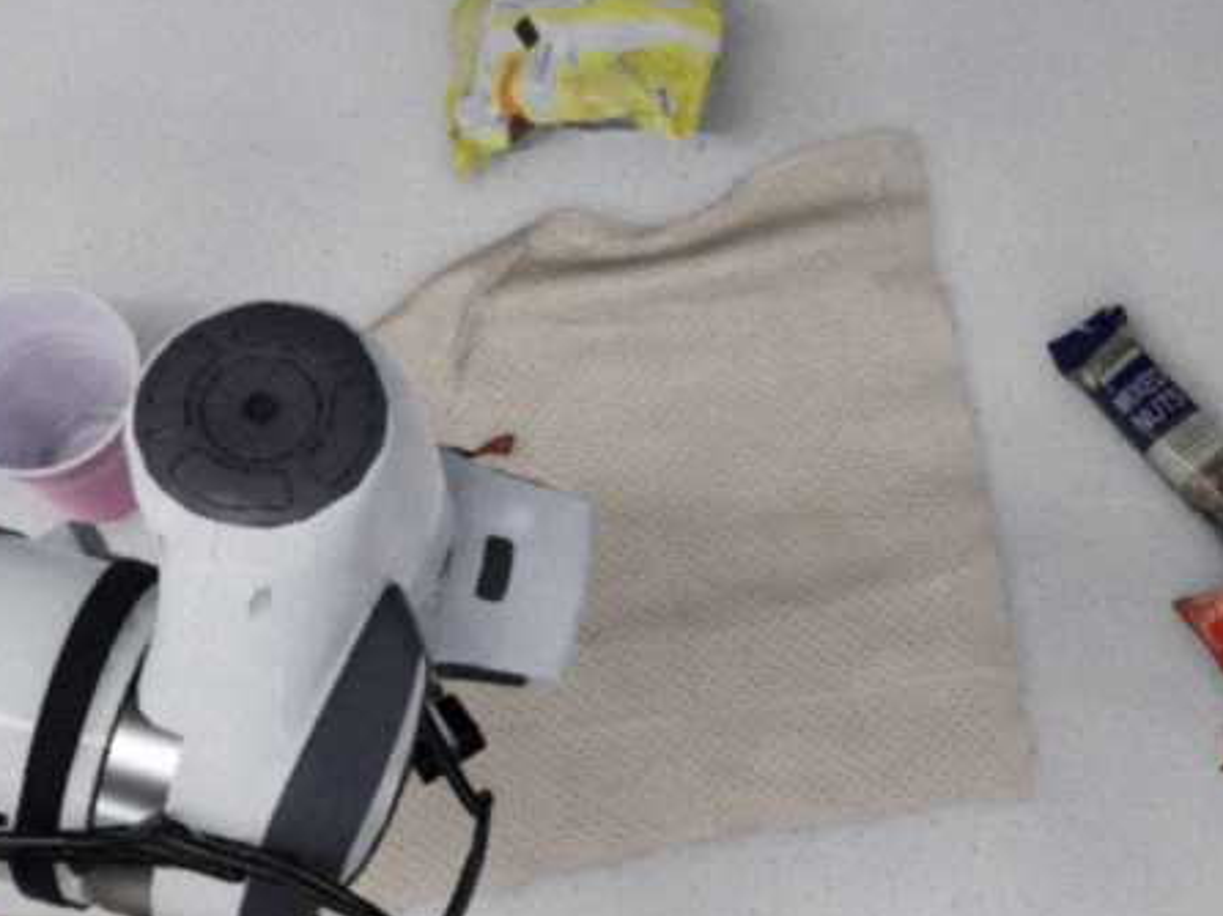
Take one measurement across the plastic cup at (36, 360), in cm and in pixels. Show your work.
True size ~ 9.5 cm
Opposite edges: (34, 493), (38, 282)
Apparent size = sqrt((38 - 34)**2 + (493 - 282)**2) = 211 px
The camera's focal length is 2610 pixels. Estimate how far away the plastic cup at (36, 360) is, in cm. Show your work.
Distance = focal length * true size / apparent size = 2610 * 9.5 / 211 = 117.5 cm
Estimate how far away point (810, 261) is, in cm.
129.7
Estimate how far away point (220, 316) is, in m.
0.726
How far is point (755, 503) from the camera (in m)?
1.257
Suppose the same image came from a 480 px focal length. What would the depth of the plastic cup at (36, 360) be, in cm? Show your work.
Distance = focal length * true size / apparent size = 480 * 9.5 / 211 = 21.6 cm
